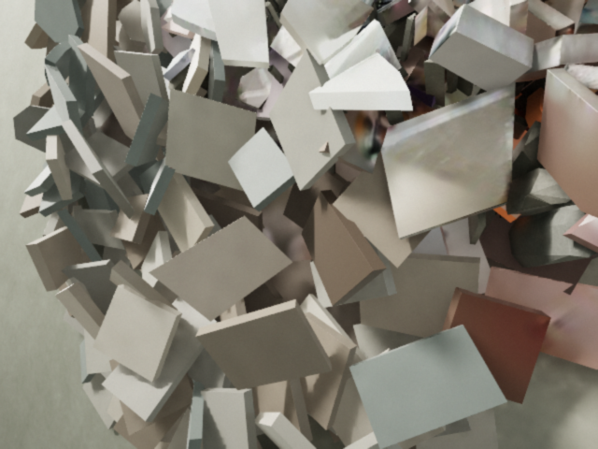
Q: How far is the rough stone seen at column 545, row 246 located from the grey stone block seen at column 467, row 49?
Options: 10.0 centimetres | 23.1 centimetres | 15.2 centimetres | 6.6 centimetres
A: 23.1 centimetres
Q: Checking: how far is pixel column 452, row 129 from pixel column 227, row 34?
Options: 58.5 centimetres | 33.1 centimetres
A: 33.1 centimetres
Q: In this picture, how far from the camera is the rough stone seen at column 545, row 246?
Options: 33.8 centimetres | 66.2 centimetres | 17.2 centimetres | 8.8 centimetres
A: 33.8 centimetres
Q: Tell me which of pixel column 452, row 129 and the grey stone block seen at column 467, row 49 is more distant from the lens.
Options: the grey stone block seen at column 467, row 49 | pixel column 452, row 129
A: pixel column 452, row 129
Q: Give me the range from the camera to pixel column 550, row 60.
Options: 28.7 centimetres | 56.4 centimetres
A: 28.7 centimetres
Q: For this image, is pixel column 459, row 202 less than 72 centimetres away from the camera?
Options: No | Yes
A: Yes
Q: whats closer to the camera pixel column 227, row 34 or pixel column 439, row 166
Options: pixel column 227, row 34 | pixel column 439, row 166
A: pixel column 439, row 166
Q: Depth of pixel column 484, row 42 from the viewer?
Options: 28.7 centimetres | 16.7 centimetres | 9.7 centimetres
A: 28.7 centimetres
